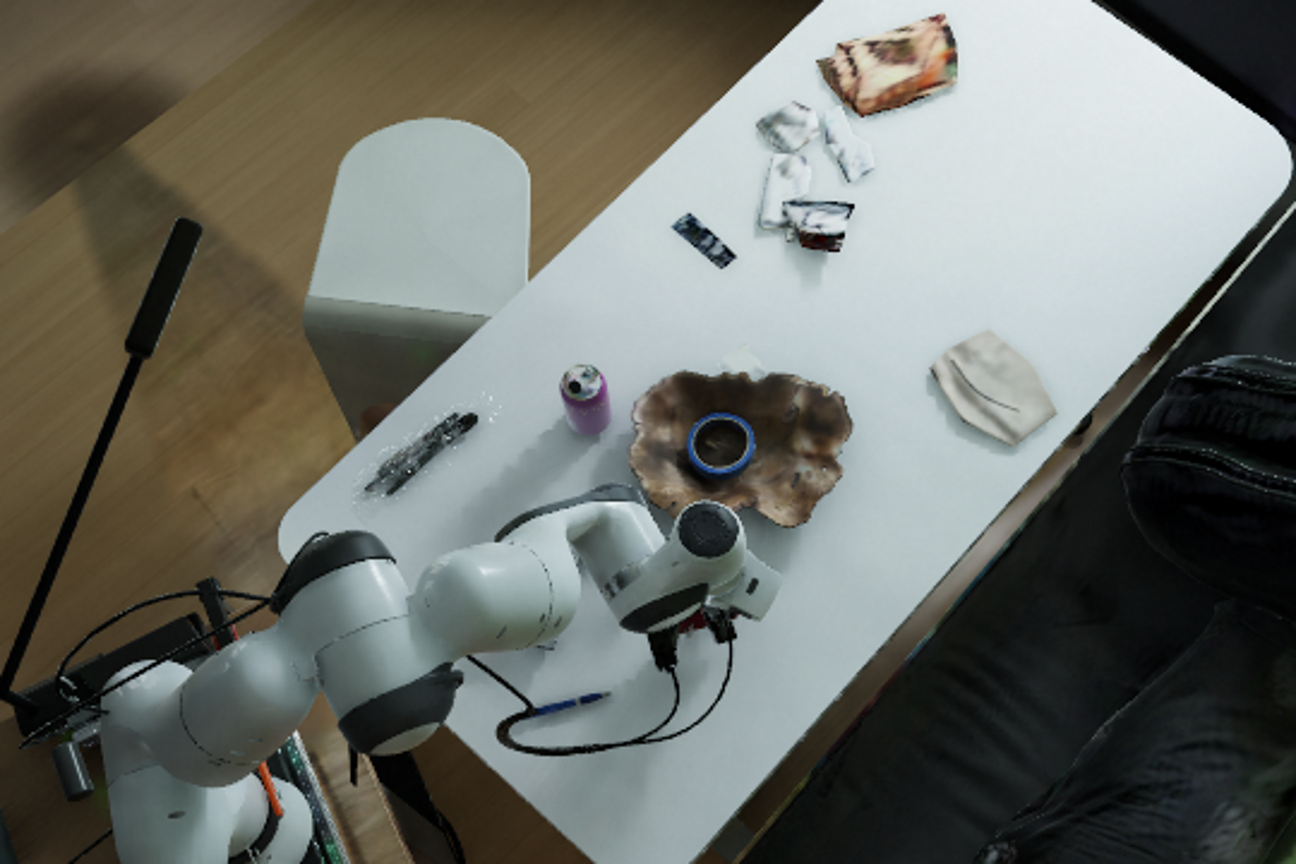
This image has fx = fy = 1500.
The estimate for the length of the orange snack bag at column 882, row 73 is twenty-two centimetres.
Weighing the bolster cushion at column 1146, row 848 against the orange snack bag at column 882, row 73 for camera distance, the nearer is the bolster cushion.
